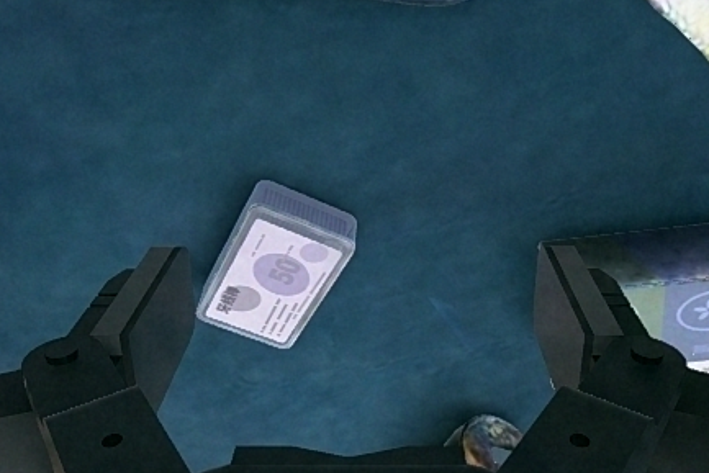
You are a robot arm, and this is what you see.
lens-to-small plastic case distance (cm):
36
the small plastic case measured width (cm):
6
